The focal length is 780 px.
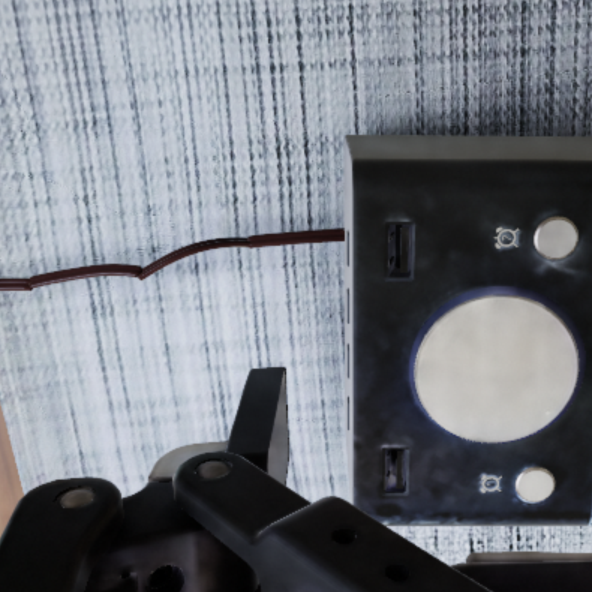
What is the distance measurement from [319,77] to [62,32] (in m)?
0.08

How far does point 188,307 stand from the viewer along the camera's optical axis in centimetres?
25.7

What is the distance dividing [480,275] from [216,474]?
3.56 inches

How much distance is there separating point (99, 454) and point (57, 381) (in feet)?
0.10

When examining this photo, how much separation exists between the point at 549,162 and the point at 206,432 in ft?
0.50

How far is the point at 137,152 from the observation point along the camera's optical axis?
0.795 feet

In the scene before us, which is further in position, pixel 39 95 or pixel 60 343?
pixel 60 343

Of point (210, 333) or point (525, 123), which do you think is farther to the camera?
point (210, 333)

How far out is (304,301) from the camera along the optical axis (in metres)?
0.25

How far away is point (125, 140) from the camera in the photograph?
0.792ft

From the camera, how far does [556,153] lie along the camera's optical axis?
0.613 feet

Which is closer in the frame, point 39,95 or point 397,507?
point 397,507

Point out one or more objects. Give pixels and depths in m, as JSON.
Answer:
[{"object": "small black box", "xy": [447, 239], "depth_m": 0.177}]

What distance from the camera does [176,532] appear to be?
0.11m

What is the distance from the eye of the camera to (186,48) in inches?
9.11

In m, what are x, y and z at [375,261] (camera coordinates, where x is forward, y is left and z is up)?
(0.180, -0.019, 0.008)

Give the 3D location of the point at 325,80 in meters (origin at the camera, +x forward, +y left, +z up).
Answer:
(0.232, -0.009, 0.064)

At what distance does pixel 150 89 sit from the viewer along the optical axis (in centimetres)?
23.6
